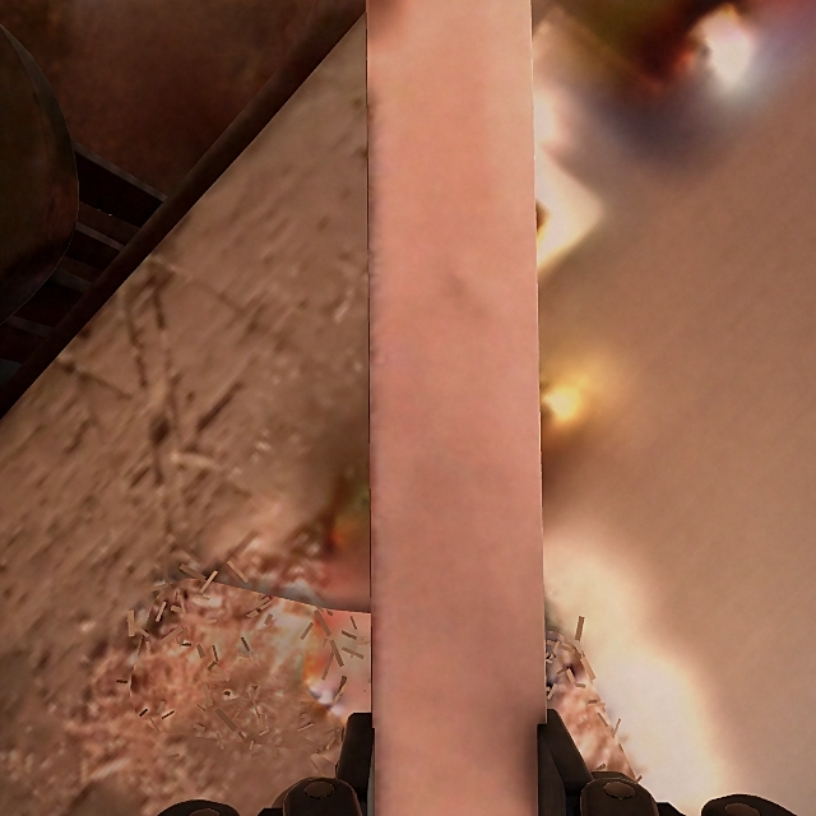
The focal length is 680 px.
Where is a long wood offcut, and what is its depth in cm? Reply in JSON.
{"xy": [451, 578], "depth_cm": 15.1}
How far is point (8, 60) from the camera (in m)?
0.399
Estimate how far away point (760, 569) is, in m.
0.237
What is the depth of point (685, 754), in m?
0.236
